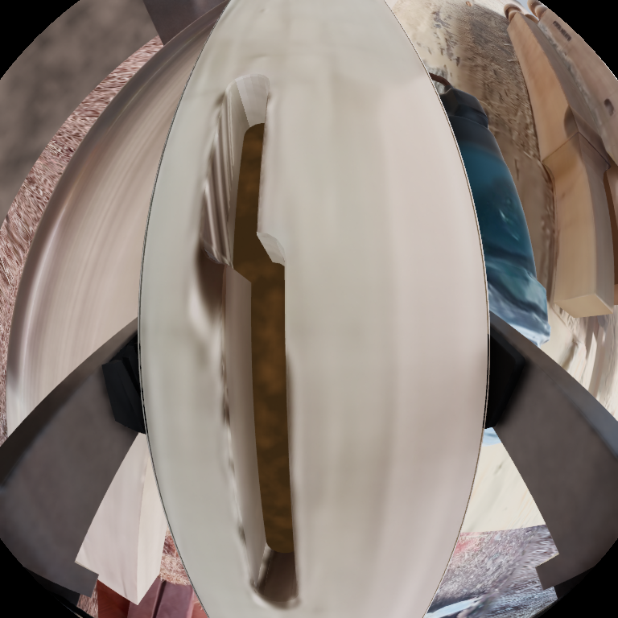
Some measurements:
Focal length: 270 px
Is the point at (498, 280) nearer the camera than the point at (259, 463), or is it the reverse? Tell me briefly.
The point at (259, 463).
Depth to the point at (67, 387), please. A rough figure will do. Tell me briefly.
Depth: 3cm.
Check: the point at (404, 233) nearer than 10cm to camera? Return a boolean.
True
Of the point at (444, 96) and the point at (161, 390), which sits deeper in the scene? Tell me briefly.
The point at (444, 96) lies farther out.
What distance separates the point at (446, 447) from the camera? A rough figure will do. Tell me briefly.
Somewhere near 4cm.
